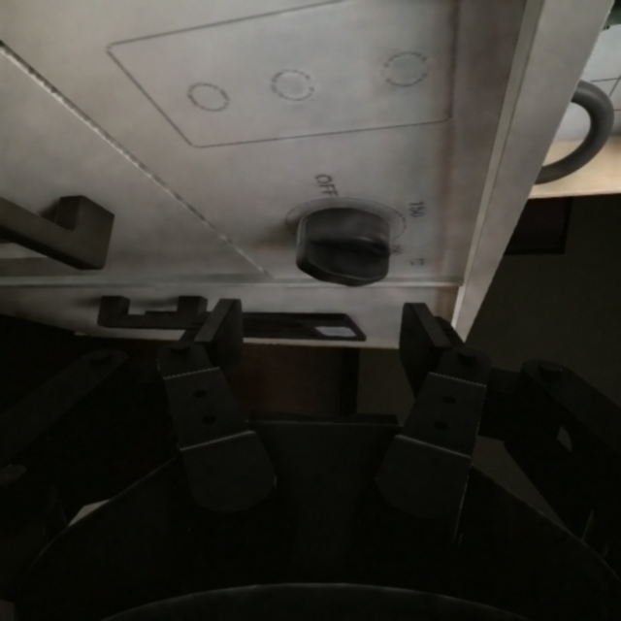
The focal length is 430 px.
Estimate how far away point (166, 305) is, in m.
0.375
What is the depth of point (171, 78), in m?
0.109
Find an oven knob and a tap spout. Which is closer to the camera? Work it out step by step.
Oven knob: pixel (351, 256), depth ≈ 18.0 cm
Tap spout: pixel (588, 149), depth ≈ 44.8 cm
Depths: 18.0 < 44.8
Closer to the camera: oven knob
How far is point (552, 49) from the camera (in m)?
0.080
